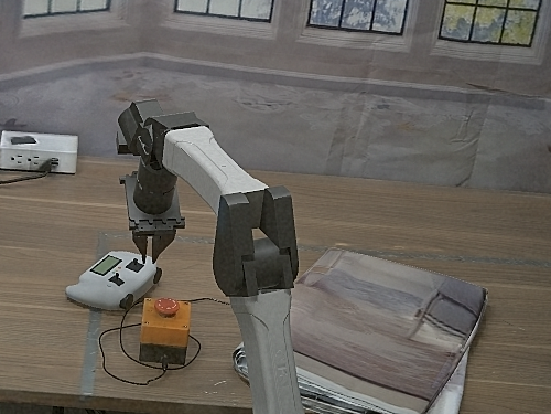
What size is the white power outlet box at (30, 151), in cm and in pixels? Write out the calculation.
Actual span ≈ 13.8 cm
Opposite edges: (0, 150), (76, 155)
Apparent span = sqrt((76 - 0)^2 + (155 - 150)^2) = 76 px
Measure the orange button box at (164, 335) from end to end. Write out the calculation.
Actual span ≈ 9.8 cm
Opposite edges: (162, 363), (168, 298)
Apparent span = sqrt((168 - 162)^2 + (363 - 298)^2) = 65 px
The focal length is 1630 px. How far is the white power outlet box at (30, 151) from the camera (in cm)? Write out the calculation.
Distance from the camera = focal length * actual span / apparent span = 1630 * 13.8 / 76 = 296.0 cm
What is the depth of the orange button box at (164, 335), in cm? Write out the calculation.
Distance from the camera = focal length * actual span / apparent span = 1630 * 9.8 / 65 = 245.8 cm
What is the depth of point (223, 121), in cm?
295.9
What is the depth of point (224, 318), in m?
2.545
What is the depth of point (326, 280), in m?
2.604
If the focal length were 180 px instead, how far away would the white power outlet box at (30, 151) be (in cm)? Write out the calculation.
Distance from the camera = focal length * actual span / apparent span = 180 * 13.8 / 76 = 32.7 cm
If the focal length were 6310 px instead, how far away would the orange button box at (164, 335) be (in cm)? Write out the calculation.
Distance from the camera = focal length * actual span / apparent span = 6310 * 9.8 / 65 = 951.4 cm
